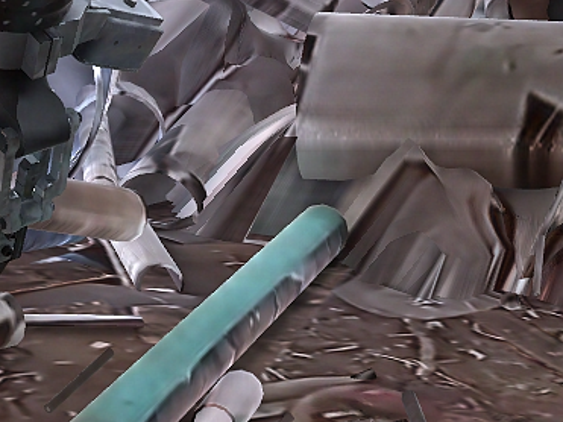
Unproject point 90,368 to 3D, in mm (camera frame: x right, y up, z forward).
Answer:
(-80, -65, 772)

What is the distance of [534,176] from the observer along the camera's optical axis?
104.1 centimetres

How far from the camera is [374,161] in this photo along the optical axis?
3.465ft

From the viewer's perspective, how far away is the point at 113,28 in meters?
0.778

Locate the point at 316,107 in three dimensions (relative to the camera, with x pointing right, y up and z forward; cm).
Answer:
(2.0, 5.8, 104.7)

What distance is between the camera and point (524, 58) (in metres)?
1.029

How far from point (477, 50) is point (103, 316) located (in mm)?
264

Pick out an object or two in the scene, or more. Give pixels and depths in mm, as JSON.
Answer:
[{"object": "large dirty grey pipe", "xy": [501, 119], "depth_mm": 1026}, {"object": "short white cylinder", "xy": [232, 390], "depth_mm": 816}]

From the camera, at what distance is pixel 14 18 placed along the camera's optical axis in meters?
0.726

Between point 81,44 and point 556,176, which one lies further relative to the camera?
point 556,176

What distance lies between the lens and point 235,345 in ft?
2.815

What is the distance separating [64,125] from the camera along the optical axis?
29.91 inches

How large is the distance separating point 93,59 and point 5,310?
0.155 metres

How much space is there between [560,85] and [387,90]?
0.095 meters

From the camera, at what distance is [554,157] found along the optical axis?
40.46 inches

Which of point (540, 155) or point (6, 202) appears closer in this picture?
point (6, 202)

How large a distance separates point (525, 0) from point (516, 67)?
232 mm
